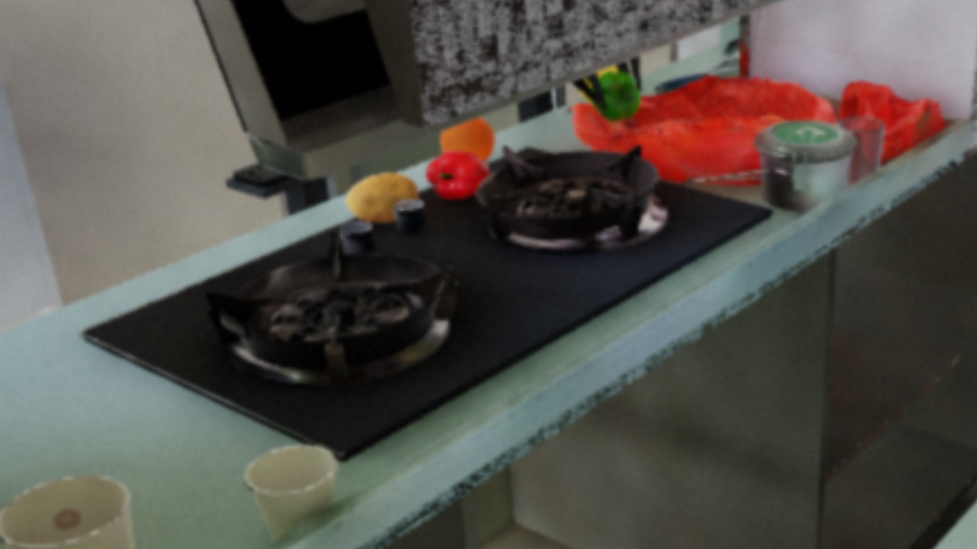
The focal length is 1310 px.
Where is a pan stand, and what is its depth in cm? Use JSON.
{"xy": [561, 227], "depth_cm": 162.1}
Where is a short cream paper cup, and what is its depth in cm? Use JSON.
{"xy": [292, 480], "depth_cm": 114.9}
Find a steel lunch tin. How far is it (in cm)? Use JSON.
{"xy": [807, 157], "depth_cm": 170.6}
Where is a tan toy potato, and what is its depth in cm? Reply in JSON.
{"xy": [384, 189], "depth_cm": 169.1}
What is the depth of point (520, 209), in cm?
173.7
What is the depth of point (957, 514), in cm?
248.7
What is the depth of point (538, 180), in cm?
179.7
